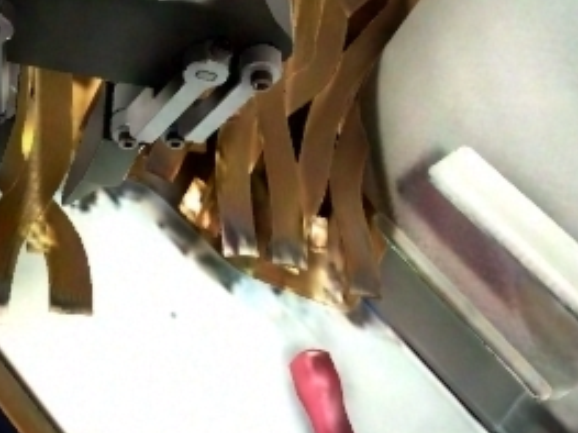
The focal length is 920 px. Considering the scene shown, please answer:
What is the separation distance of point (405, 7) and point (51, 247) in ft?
0.732

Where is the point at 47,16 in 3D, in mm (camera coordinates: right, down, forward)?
(-56, -46, 204)

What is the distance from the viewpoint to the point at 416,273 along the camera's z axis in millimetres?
399

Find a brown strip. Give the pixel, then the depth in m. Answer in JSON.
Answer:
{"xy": [34, 214], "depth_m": 0.299}

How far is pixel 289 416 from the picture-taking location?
1.118 feet

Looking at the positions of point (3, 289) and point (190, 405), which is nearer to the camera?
point (3, 289)

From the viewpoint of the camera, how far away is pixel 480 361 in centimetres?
39.0

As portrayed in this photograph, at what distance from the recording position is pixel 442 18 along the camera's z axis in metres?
0.349

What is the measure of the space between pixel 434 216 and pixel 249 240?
0.084 metres

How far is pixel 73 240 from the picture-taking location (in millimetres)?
302

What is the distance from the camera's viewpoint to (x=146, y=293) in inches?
13.43

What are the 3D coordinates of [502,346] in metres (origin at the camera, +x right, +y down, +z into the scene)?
(0.086, 0.052, 0.391)

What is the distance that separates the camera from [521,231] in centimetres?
32.2

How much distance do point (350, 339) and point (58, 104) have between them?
0.146 meters

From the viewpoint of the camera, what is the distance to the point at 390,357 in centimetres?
37.3

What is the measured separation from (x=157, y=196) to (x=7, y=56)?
6.02 inches
